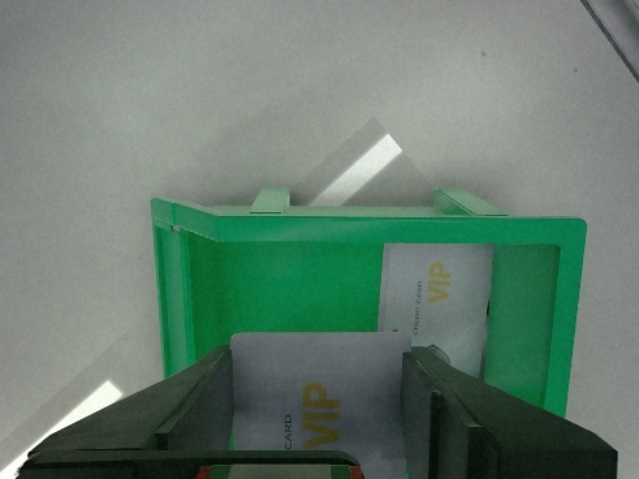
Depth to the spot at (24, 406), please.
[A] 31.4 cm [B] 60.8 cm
[A] 31.4 cm
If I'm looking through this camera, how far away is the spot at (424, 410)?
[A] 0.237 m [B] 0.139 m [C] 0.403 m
[B] 0.139 m
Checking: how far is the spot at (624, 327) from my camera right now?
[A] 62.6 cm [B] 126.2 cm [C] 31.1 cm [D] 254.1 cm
[C] 31.1 cm
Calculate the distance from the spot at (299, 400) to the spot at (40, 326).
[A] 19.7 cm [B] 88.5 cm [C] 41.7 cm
[A] 19.7 cm
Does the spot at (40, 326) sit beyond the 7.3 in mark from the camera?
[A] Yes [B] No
[A] Yes
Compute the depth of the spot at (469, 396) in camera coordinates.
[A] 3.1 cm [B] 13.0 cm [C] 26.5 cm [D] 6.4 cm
[B] 13.0 cm
